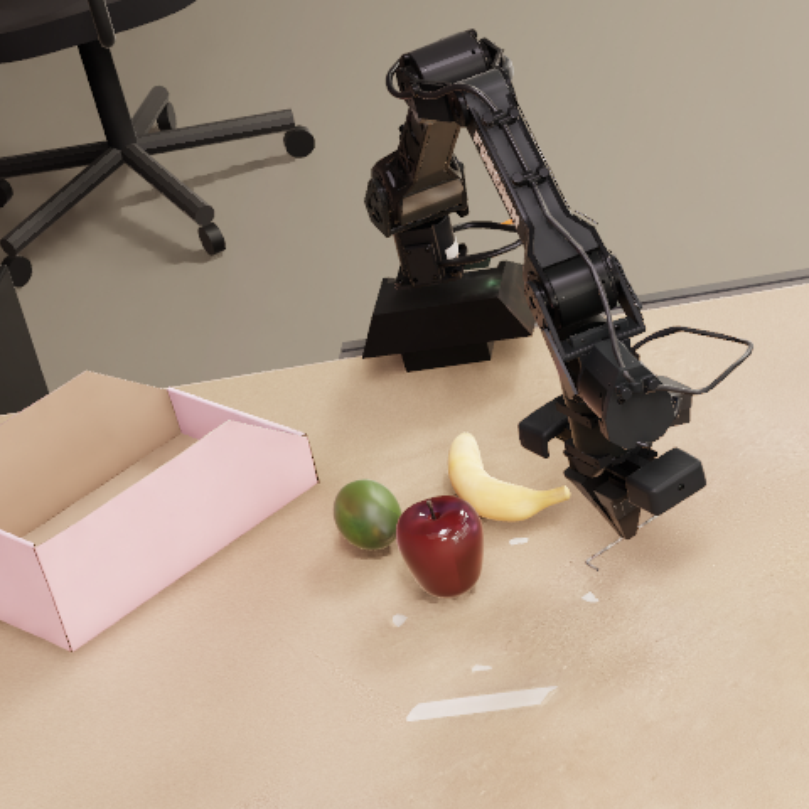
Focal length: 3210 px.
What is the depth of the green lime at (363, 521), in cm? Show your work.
Real size ≈ 6.3 cm
Edge pixels: (357, 547), (375, 480)
Apparent size = √((375 - 357)² + (547 - 480)²) = 69 px
Depth = focal length × real size / apparent size = 3210 × 6.3 / 69 = 293.1 cm
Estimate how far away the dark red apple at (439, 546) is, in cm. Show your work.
Real size ≈ 8.8 cm
Edge pixels: (439, 495), (439, 598)
Apparent size = 598 - 495 = 103 px
Depth = focal length × real size / apparent size = 3210 × 8.8 / 103 = 274.3 cm
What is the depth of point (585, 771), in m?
2.521
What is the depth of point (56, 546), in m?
2.783
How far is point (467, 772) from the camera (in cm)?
255.2
